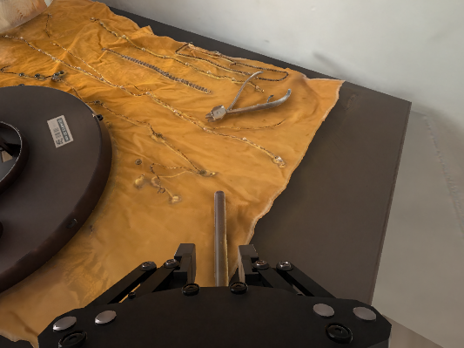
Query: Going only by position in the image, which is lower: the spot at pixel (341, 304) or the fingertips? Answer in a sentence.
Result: In the image, the spot at pixel (341, 304) appears lower than the fingertips.
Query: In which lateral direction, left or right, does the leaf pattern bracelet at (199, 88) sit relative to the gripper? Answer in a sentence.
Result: Measured against the claw, the leaf pattern bracelet at (199, 88) lies left.
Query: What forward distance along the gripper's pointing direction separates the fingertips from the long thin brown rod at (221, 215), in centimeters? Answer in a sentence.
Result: Along the tool axis, the long thin brown rod at (221, 215) sits beyond the tool tip by 4 cm.
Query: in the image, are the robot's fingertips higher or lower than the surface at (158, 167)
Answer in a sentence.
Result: In the image, the robot's fingertips appear lower than the surface at (158, 167).
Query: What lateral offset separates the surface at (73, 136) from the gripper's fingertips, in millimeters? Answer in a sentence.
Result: The left/right gap between the gripper fingers and the surface at (73, 136) measures 125 mm left.
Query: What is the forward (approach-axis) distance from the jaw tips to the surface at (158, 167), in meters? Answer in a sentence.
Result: The surface at (158, 167) lies ahead of the gripper tips, along the gripper axis, by 0.08 m.
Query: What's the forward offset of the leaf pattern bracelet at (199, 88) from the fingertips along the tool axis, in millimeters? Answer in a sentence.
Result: The fingertips would draw even with the leaf pattern bracelet at (199, 88) after a forward move of 145 mm.
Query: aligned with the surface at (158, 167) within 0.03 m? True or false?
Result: False
